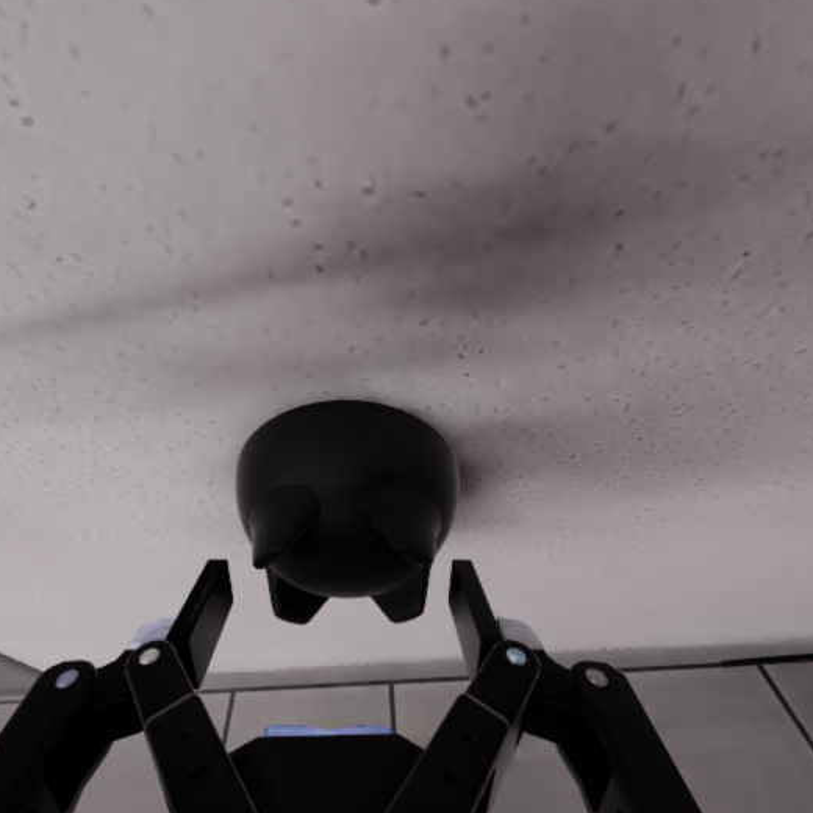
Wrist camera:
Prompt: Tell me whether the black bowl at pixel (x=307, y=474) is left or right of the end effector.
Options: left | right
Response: left

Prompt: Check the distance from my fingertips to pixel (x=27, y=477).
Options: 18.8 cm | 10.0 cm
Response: 18.8 cm

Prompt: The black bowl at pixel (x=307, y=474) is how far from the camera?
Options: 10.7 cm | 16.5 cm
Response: 16.5 cm

